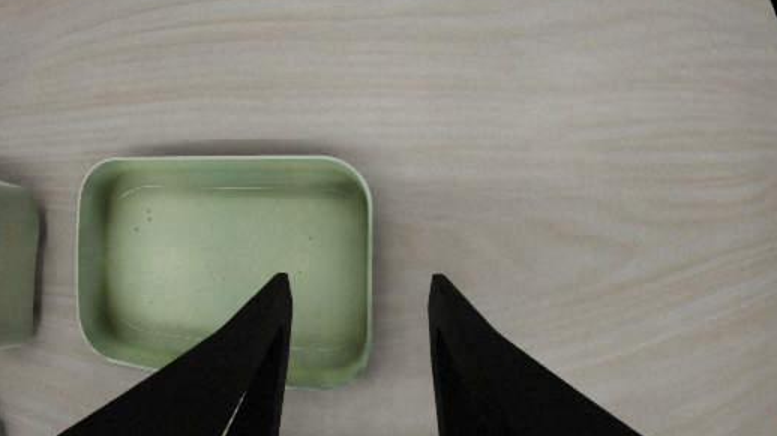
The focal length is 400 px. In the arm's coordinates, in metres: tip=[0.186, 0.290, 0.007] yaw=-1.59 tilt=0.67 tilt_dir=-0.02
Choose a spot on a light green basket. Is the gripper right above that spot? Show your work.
Light green basket: at (0, 274)
Going straight down, the gripper lands at: (361, 275)
Offset right in the image ~ -0.167 m
Offset up in the image ~ -0.011 m
Image right, in the arm's axes = (cos(yaw), sin(yaw)) = (cos(-1.59), sin(-1.59)) = (-0.019, -1.000)
Image up, in the arm's axes = (-sin(yaw), cos(yaw)) = (1.000, -0.019)
Move = offset right * image right + offset up * image up = -0.167 * (-0.019, -1.000) + (-0.011) * (1.000, -0.019) = (-0.008, 0.167) m
New position = tip + move = (0.186, 0.290) + (-0.008, 0.167) = (0.178, 0.457) m
Distance to move = sqrt((-0.008)**2 + 0.167**2) = 0.167 m
Lined up (within 0.02 m)? 0.167 >= 0.02, so no
